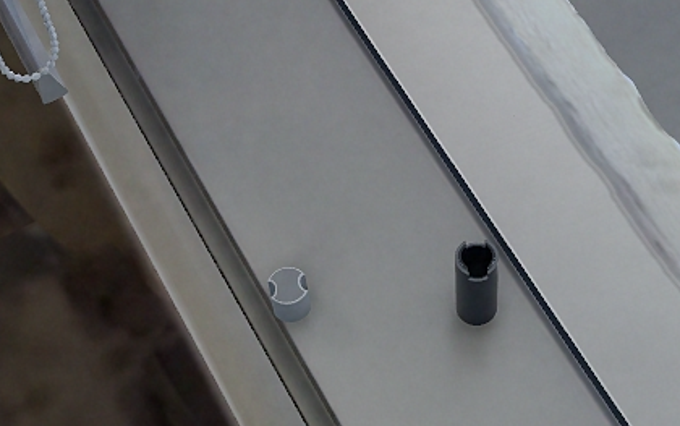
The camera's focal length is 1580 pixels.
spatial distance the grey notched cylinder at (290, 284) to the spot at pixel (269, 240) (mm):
50
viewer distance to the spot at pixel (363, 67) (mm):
985
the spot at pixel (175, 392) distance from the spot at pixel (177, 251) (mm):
417
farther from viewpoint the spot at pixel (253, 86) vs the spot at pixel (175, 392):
spot at pixel (175, 392)
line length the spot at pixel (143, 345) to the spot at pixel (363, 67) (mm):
1154
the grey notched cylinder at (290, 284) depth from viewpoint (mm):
886
